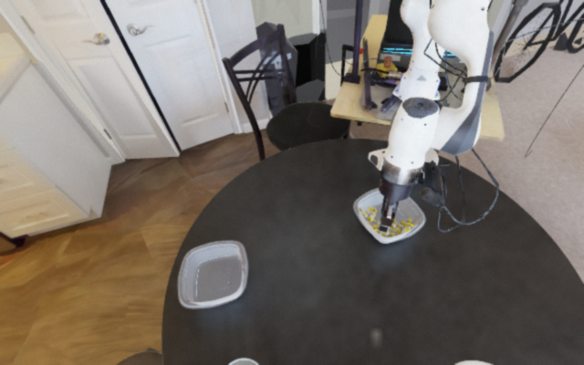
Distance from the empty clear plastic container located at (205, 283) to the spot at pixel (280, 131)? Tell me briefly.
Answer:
Around 3.5 feet, point to point.
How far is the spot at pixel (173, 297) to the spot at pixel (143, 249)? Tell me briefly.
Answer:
Best guess: 3.8 feet.
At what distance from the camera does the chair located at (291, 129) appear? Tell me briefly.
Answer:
Approximately 5.4 feet.
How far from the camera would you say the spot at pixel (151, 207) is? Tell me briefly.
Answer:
6.3 feet, roughly.
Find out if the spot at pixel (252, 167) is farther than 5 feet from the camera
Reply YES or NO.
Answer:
NO
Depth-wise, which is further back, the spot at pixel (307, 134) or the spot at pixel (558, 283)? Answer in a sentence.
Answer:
The spot at pixel (307, 134) is the farther one.
